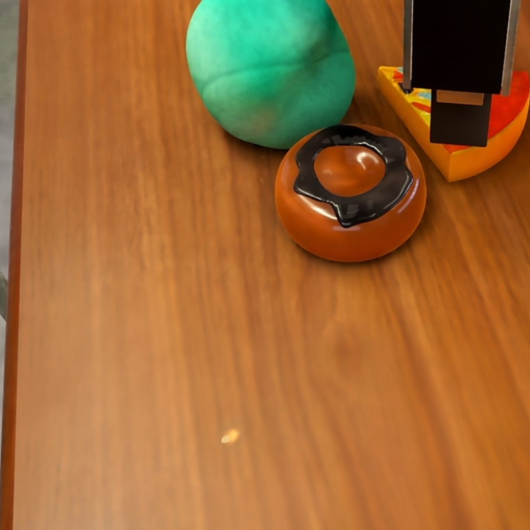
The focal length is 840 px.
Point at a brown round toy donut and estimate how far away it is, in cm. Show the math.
Position in the image: (326, 186)
Endpoints: (275, 192), (426, 192)
Span in the image = 426 - 275 = 151 px
Actual span ~ 5.9 cm
Depth = focal length * actual span / span in the image = 840 * 5.9 / 151 = 32.8 cm
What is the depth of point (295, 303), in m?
0.318
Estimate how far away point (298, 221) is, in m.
0.317
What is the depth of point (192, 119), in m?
0.383
